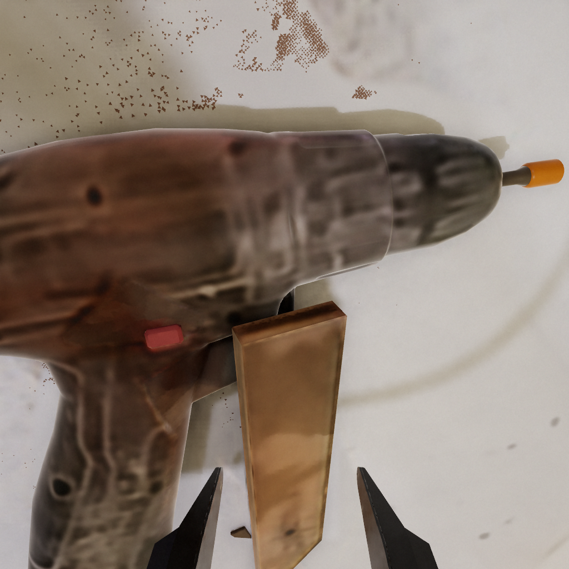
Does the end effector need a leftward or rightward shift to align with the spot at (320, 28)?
right
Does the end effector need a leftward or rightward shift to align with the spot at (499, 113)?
right
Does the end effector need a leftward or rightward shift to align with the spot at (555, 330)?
right
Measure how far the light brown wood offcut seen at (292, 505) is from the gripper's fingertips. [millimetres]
42 millimetres
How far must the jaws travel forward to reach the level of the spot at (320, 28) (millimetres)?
45 millimetres
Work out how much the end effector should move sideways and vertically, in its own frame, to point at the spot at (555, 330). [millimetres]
right 131 millimetres and up 20 millimetres
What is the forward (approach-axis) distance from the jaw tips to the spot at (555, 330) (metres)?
0.069 metres
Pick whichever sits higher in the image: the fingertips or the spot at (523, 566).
the fingertips
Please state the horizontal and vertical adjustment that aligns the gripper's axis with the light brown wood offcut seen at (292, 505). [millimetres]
right 2 millimetres and down 37 millimetres
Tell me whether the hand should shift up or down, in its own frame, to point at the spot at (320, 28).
up
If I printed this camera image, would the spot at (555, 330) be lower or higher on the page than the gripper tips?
higher
